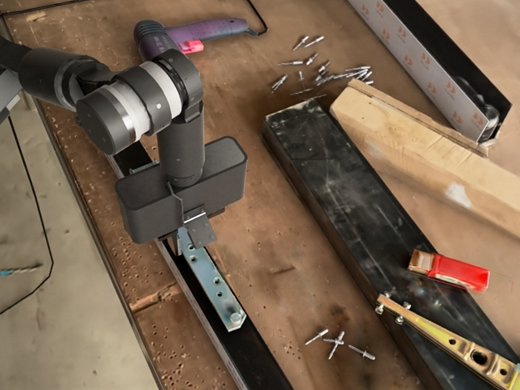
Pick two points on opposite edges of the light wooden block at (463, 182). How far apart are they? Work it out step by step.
Real size ≈ 10.5 cm
Edge pixels: (451, 206), (483, 145)
Size in the image = √((483 − 451)² + (206 − 145)²) = 69 px
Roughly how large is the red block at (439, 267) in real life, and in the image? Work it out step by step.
Real size ≈ 10.1 cm
Edge pixels: (410, 258), (488, 283)
Size in the image = √((488 − 410)² + (283 − 258)²) = 82 px
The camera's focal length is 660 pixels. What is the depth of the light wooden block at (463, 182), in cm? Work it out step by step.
Depth = focal length × real size / size in the image = 660 × 10.5 / 69 = 100.4 cm
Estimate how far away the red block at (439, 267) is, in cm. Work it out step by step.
Depth = focal length × real size / size in the image = 660 × 10.1 / 82 = 81.3 cm
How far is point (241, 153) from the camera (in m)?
0.750
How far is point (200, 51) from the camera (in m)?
1.149
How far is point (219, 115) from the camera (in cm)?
106.1
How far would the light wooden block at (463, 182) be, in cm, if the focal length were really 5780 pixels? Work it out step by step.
Depth = focal length × real size / size in the image = 5780 × 10.5 / 69 = 879.6 cm
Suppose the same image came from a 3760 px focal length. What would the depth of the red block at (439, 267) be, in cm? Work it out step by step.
Depth = focal length × real size / size in the image = 3760 × 10.1 / 82 = 463.1 cm
